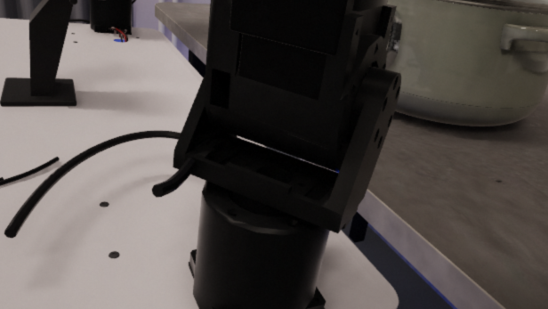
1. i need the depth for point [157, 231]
26.4cm
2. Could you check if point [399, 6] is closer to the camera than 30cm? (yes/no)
no
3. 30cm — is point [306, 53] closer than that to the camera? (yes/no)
yes
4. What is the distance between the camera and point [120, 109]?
42.0cm
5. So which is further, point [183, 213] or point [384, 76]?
point [183, 213]
